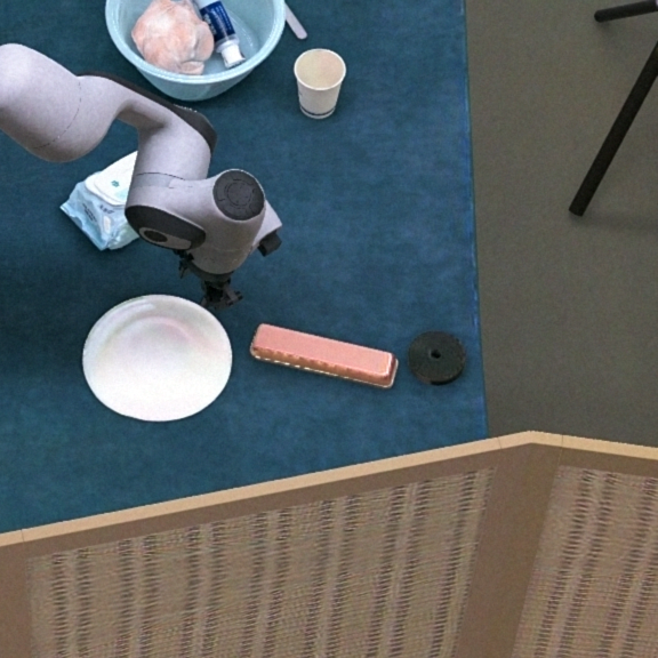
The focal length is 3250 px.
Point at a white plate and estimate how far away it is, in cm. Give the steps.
Location: (141, 335)
Edges: (83, 358), (231, 358)
Size in pixels = 231 - 83 = 148 px
True size ≈ 20.6 cm
Distance from the camera = focal length · true size / size in pixels = 3250 · 20.6 / 148 = 452.4 cm
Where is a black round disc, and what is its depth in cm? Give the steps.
Location: (443, 368)
Edges: (408, 358), (465, 358)
Size in pixels = 465 - 408 = 57 px
True size ≈ 8.0 cm
Distance from the camera = focal length · true size / size in pixels = 3250 · 8.0 / 57 = 456.1 cm
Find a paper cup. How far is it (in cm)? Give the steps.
Location: (320, 75)
Edges: (306, 114), (326, 49)
Size in pixels = √((326 - 306)² + (114 - 49)²) = 68 px
True size ≈ 10.2 cm
Distance from the camera = focal length · true size / size in pixels = 3250 · 10.2 / 68 = 487.5 cm
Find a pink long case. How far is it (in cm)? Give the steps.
Location: (275, 342)
Edges: (254, 338), (394, 371)
Size in pixels = √((394 - 254)² + (371 - 338)²) = 144 px
True size ≈ 20.0 cm
Distance from the camera = focal length · true size / size in pixels = 3250 · 20.0 / 144 = 451.4 cm
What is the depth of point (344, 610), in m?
3.60
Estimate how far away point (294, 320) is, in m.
4.56
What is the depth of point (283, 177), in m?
4.70
